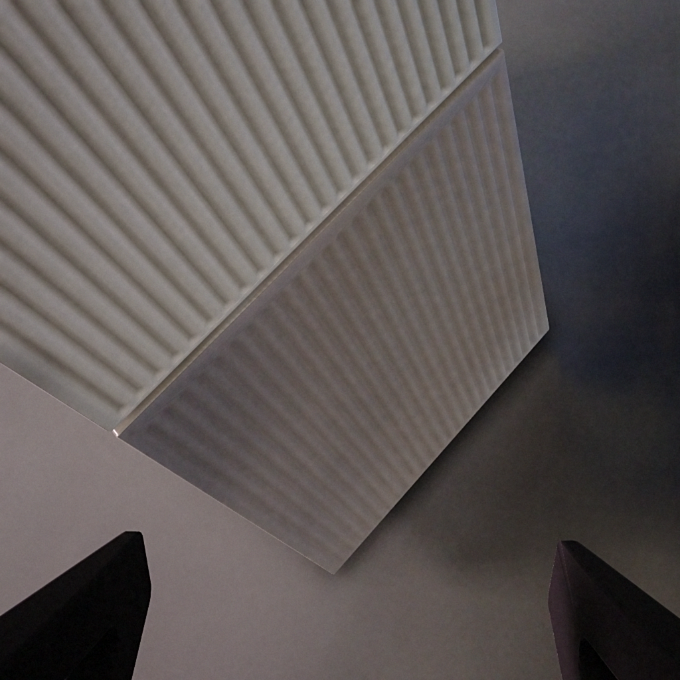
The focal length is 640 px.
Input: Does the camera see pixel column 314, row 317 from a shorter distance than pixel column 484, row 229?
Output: Yes.
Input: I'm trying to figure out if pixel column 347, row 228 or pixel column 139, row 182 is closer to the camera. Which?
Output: Pixel column 139, row 182.
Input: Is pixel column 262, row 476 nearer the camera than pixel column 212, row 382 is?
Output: No.
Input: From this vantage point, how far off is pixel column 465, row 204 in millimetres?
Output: 205 mm.
